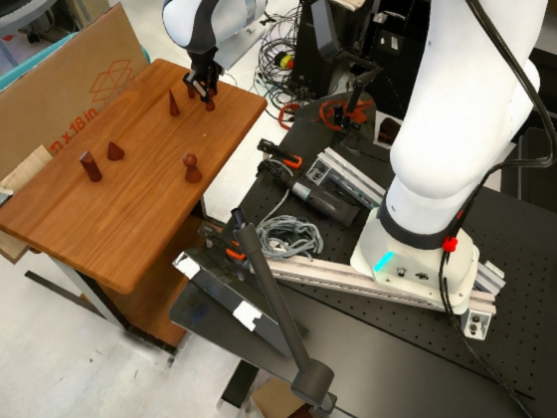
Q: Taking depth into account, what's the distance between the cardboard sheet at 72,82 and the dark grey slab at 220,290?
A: About 23.8 in.
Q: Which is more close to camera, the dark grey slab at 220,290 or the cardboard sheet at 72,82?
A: The dark grey slab.
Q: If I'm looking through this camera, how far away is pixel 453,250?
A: About 26.4 in.
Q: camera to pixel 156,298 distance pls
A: About 59.4 in.
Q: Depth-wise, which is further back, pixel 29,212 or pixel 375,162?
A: Pixel 375,162.
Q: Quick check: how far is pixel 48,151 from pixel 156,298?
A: About 28.1 in.
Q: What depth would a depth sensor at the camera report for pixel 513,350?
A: About 29.9 in.
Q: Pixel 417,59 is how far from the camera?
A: About 72.2 in.
